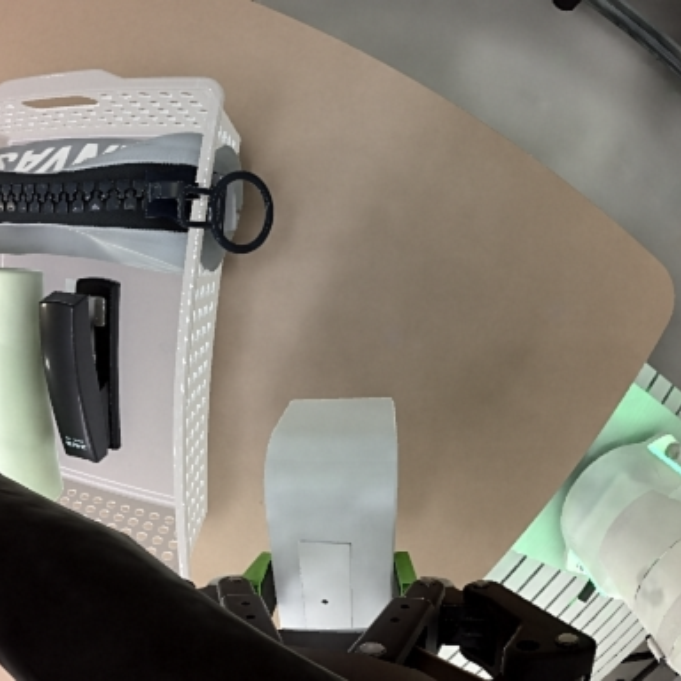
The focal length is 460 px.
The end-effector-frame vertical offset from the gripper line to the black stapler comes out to 3.8 in up.
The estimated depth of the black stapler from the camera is 9.5 in.
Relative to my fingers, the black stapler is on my left.
